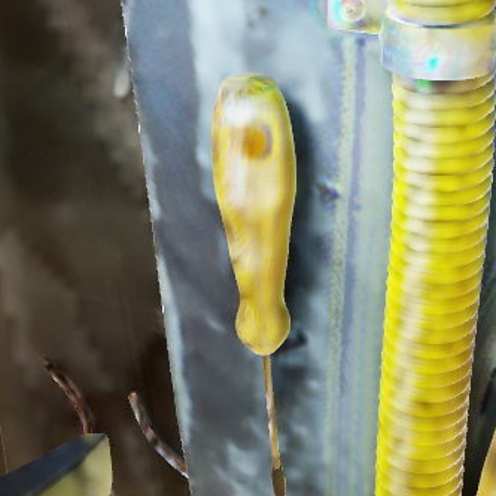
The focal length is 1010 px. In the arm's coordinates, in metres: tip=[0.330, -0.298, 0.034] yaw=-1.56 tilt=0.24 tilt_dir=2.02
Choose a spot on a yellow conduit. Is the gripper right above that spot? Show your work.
Yellow conduit: pixel (417, 449)
Where the gripper would land: (400, 210)
Error right in the image ~ 0.008 m
Error up in the image ~ -0.069 m
Image right, in the arm's axes = (cos(yaw), sin(yaw)) = (cos(-1.56), sin(-1.56)) = (0.011, -1.000)
Image up, in the arm's axes = (-sin(yaw), cos(yaw)) = (1.000, 0.011)
Move = error right * image right + error up * image up = 0.008 * (0.011, -1.000) + (-0.069) * (1.000, 0.011) = (-0.069, -0.009) m
Target = tip + move = (0.330, -0.298) + (-0.069, -0.009) = (0.261, -0.307) m
Length of the move = sqrt((-0.069)**2 + (-0.009)**2) = 0.070 m
Lined up (within 0.02 m)? 0.070 >= 0.02, so no
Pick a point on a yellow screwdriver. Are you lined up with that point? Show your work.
Yellow screwdriver: pixel (261, 195)
Where the gripper would land: (400, 210)
Error right in the image ~ -0.036 m
Error up in the image ~ -0.001 m
Image right, in the arm's axes = (cos(yaw), sin(yaw)) = (cos(-1.56), sin(-1.56)) = (0.011, -1.000)
Image up, in the arm's axes = (-sin(yaw), cos(yaw)) = (1.000, 0.011)
Move = error right * image right + error up * image up = -0.036 * (0.011, -1.000) + (-0.001) * (1.000, 0.011) = (-0.001, 0.036) m
Target = tip + move = (0.330, -0.298) + (-0.001, 0.036) = (0.329, -0.262) m
Length of the move = sqrt((-0.001)**2 + 0.036**2) = 0.036 m
Lined up (within 0.02 m)? 0.036 >= 0.02, so no
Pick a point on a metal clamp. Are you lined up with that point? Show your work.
Metal clamp: pixel (416, 60)
Where the gripper would land: (400, 210)
Error right in the image ~ 0.005 m
Error up in the image ~ 0.044 m
Image right, in the arm's axes = (cos(yaw), sin(yaw)) = (cos(-1.56), sin(-1.56)) = (0.011, -1.000)
Image up, in the arm's axes = (-sin(yaw), cos(yaw)) = (1.000, 0.011)
Move = error right * image right + error up * image up = 0.005 * (0.011, -1.000) + 0.044 * (1.000, 0.011) = (0.044, -0.005) m
Target = tip + move = (0.330, -0.298) + (0.044, -0.005) = (0.374, -0.303) m
Length of the move = sqrt(0.044**2 + (-0.005)**2) = 0.044 m
Lined up (within 0.02 m)? 0.044 >= 0.02, so no
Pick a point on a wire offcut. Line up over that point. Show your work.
Wire offcut: pixel (158, 449)
Where the gripper would land: (400, 210)
Error right in the image ~ -0.123 m
Error up in the image ~ -0.188 m
Image right, in the arm's axes = (cos(yaw), sin(yaw)) = (cos(-1.56), sin(-1.56)) = (0.011, -1.000)
Image up, in the arm's axes = (-sin(yaw), cos(yaw)) = (1.000, 0.011)
Move = error right * image right + error up * image up = -0.123 * (0.011, -1.000) + (-0.188) * (1.000, 0.011) = (-0.189, 0.121) m
Target = tip + move = (0.330, -0.298) + (-0.189, 0.121) = (0.141, -0.177) m
Length of the move = sqrt((-0.189)**2 + 0.121**2) = 0.224 m
Lined up before the move (within 0.02 m)? 0.224 >= 0.02, so no
